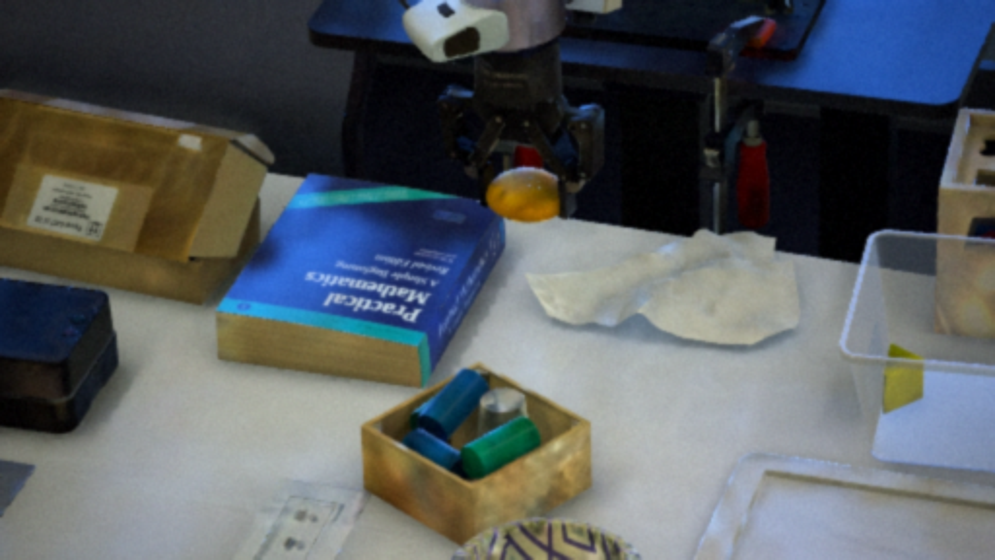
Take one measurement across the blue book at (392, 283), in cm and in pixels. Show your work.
True size ≈ 19.9 cm
Edges: (247, 263), (476, 296)
Size in pixels = √((476 - 247)² + (296 - 263)²) = 231 px
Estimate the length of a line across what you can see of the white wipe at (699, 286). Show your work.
True size ≈ 22.9 cm
Edges: (531, 286), (796, 286)
Size in pixels = 796 - 531 = 265 px
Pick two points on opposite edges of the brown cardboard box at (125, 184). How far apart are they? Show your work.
True size ≈ 16.1 cm
Edges: (107, 287), (139, 112)
Size in pixels = √((139 - 107)² + (287 - 112)²) = 178 px
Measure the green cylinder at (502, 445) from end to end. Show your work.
True size ≈ 6.6 cm
Edges: (462, 467), (536, 428)
Size in pixels = √((536 - 462)² + (467 - 428)²) = 84 px
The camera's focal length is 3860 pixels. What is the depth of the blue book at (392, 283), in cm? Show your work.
Depth = focal length × true size / size in pixels = 3860 × 19.9 / 231 = 332.5 cm
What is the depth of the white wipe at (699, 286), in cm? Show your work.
Depth = focal length × true size / size in pixels = 3860 × 22.9 / 265 = 333.6 cm
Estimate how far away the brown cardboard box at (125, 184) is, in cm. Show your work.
Depth = focal length × true size / size in pixels = 3860 × 16.1 / 178 = 349.1 cm
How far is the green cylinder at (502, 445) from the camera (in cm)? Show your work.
Depth = focal length × true size / size in pixels = 3860 × 6.6 / 84 = 303.3 cm
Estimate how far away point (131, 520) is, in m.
3.081
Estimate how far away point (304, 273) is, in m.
3.304
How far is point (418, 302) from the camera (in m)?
3.268
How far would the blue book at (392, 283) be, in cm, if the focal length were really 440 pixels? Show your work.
Depth = focal length × true size / size in pixels = 440 × 19.9 / 231 = 37.9 cm
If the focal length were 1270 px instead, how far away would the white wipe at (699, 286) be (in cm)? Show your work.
Depth = focal length × true size / size in pixels = 1270 × 22.9 / 265 = 109.7 cm
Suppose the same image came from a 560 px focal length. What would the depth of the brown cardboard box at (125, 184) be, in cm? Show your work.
Depth = focal length × true size / size in pixels = 560 × 16.1 / 178 = 50.7 cm
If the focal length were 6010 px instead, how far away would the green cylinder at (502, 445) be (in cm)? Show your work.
Depth = focal length × true size / size in pixels = 6010 × 6.6 / 84 = 472.2 cm
